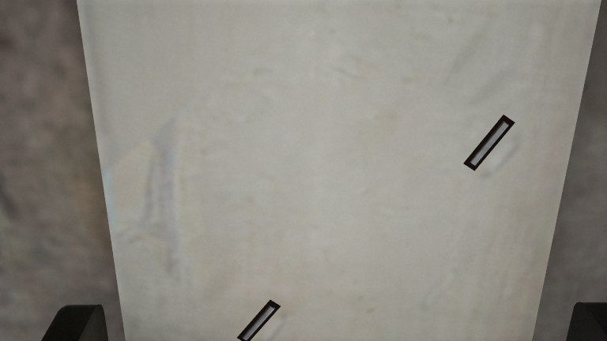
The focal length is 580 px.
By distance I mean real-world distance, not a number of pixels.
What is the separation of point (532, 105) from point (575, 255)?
0.223 ft

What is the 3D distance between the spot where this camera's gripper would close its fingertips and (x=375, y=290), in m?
0.021

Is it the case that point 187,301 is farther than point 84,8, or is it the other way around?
point 187,301

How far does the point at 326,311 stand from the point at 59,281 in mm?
78

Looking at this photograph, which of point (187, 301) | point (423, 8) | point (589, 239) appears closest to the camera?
point (423, 8)

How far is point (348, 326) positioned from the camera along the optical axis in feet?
0.349

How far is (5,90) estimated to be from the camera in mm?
126

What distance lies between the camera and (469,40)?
86 millimetres

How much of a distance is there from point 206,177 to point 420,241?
0.124 feet

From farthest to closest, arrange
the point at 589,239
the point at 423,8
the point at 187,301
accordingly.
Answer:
the point at 589,239, the point at 187,301, the point at 423,8

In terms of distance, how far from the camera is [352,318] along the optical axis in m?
0.106

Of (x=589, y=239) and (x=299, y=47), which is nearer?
(x=299, y=47)

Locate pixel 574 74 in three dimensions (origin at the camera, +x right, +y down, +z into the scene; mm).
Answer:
(41, -15, 88)

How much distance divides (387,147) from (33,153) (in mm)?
85

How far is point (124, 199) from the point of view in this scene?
9.6 cm

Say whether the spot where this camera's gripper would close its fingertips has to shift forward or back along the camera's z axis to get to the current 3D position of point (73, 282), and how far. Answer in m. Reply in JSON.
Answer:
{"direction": "forward", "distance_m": 0.024}

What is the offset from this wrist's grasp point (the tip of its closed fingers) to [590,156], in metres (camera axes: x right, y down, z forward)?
(0.058, -0.031, 0.008)

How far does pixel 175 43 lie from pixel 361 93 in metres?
0.029

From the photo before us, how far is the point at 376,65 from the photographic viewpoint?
3.44 inches

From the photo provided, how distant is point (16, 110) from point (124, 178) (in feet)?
0.164

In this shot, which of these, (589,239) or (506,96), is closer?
(506,96)

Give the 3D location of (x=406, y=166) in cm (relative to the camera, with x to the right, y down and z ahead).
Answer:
(1.7, -0.1, 9.4)

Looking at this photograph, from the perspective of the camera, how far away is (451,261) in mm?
101

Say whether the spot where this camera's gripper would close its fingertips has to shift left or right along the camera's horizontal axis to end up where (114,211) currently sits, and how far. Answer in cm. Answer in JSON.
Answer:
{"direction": "left", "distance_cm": 3.8}

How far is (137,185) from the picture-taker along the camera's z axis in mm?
95

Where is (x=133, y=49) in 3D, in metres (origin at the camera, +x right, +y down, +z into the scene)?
(-0.025, -0.018, 0.086)

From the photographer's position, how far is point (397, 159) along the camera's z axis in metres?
0.093
